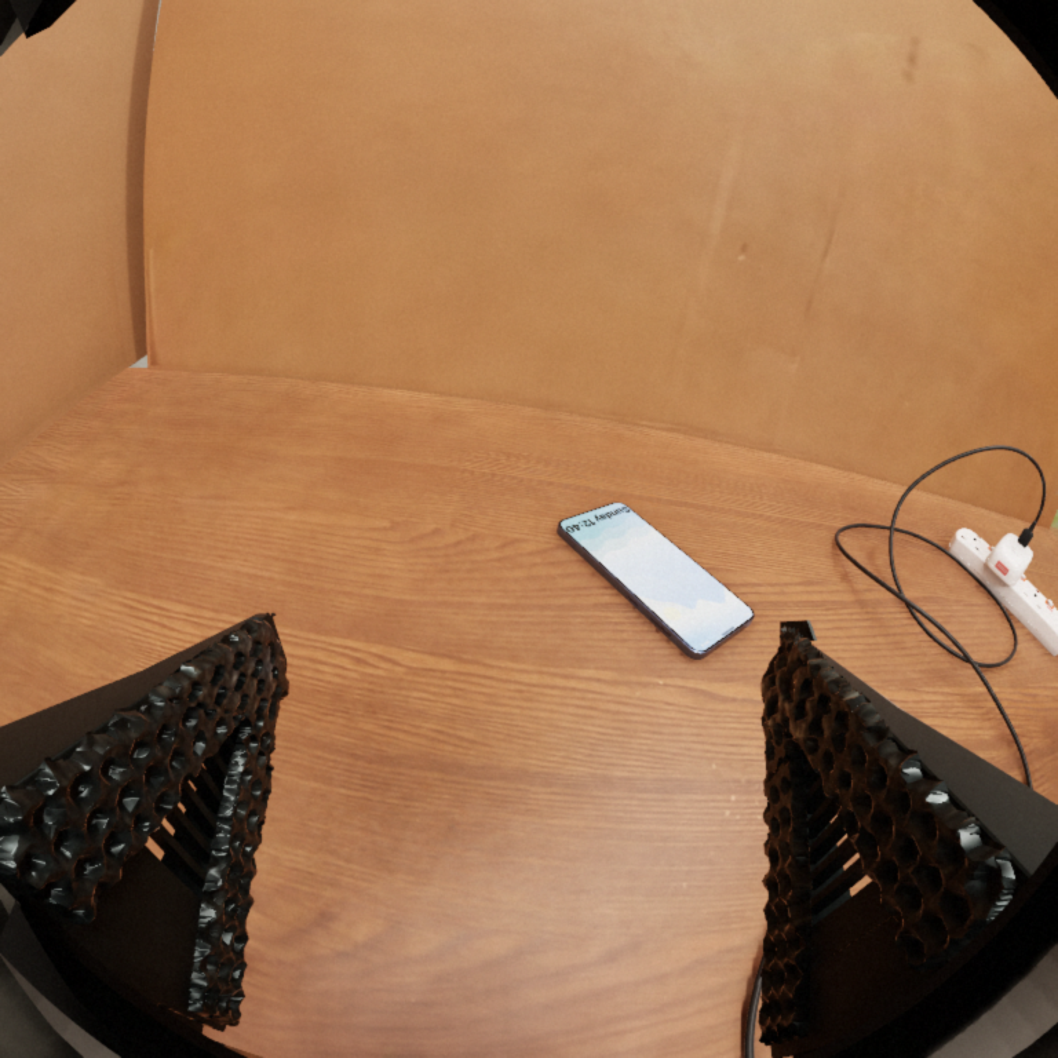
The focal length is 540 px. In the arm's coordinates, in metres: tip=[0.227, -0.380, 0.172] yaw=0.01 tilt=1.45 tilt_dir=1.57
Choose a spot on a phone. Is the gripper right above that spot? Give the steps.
Phone: at (641, 562)
Going straight down, the gripper lands at: (469, 887)
Gap right in the image ~ 0.105 m
Gap up in the image ~ 0.240 m
Image right, in the arm's axes = (cos(yaw), sin(yaw)) = (cos(0.01), sin(0.01)) = (1.000, 0.010)
Image up, in the arm's axes = (-sin(yaw), cos(yaw)) = (-0.010, 1.000)
Move = gap right * image right + gap up * image up = 0.105 * (1.000, 0.010) + 0.240 * (-0.010, 1.000) = (0.103, 0.241) m
Target = tip + move = (0.227, -0.380) + (0.103, 0.241) = (0.330, -0.139) m
Distance to move = sqrt(0.103**2 + 0.241**2) = 0.262 m
Lined up (within 0.02 m)? 0.262 >= 0.02, so no
